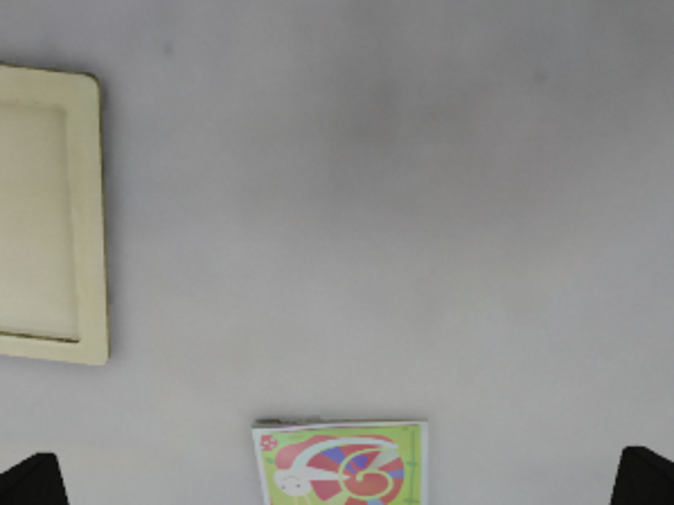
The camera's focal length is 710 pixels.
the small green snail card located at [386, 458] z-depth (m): 0.28
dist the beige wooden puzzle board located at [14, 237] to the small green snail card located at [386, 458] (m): 0.16
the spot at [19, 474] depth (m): 0.10
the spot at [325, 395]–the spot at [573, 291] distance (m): 0.10
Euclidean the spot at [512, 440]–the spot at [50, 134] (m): 0.20
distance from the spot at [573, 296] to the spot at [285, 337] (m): 0.10
